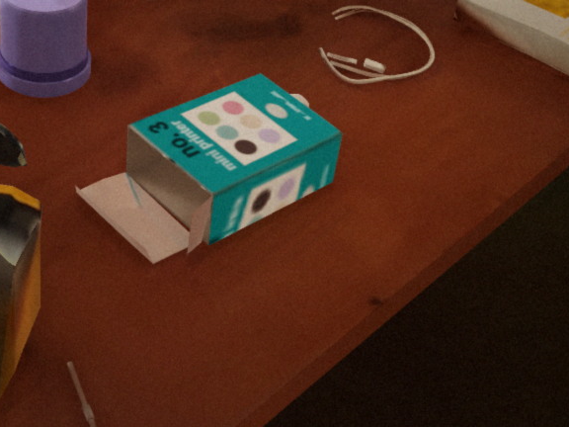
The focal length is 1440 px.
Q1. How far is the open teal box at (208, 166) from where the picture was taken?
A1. 101.1 cm

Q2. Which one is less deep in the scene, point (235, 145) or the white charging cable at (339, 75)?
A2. point (235, 145)

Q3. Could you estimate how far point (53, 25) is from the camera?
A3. 109.1 cm

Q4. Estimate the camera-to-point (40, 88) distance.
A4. 112.1 cm

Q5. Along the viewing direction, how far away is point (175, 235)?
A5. 101.9 cm

